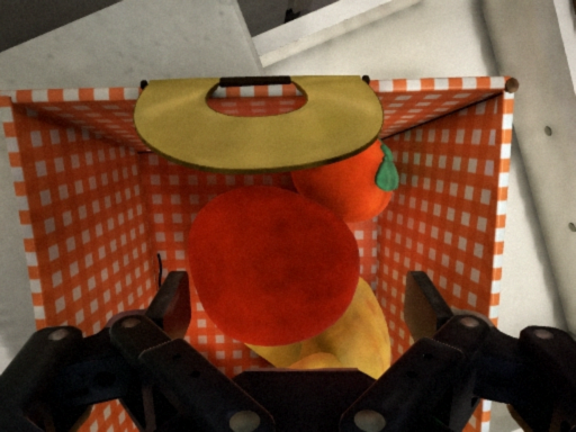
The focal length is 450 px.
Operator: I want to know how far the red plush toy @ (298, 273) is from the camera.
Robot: 17.7 cm.
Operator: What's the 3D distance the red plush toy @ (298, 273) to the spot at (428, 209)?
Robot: 7.8 cm.
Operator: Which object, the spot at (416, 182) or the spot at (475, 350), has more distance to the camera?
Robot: The spot at (416, 182).
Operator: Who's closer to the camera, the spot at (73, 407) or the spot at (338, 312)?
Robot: The spot at (73, 407).
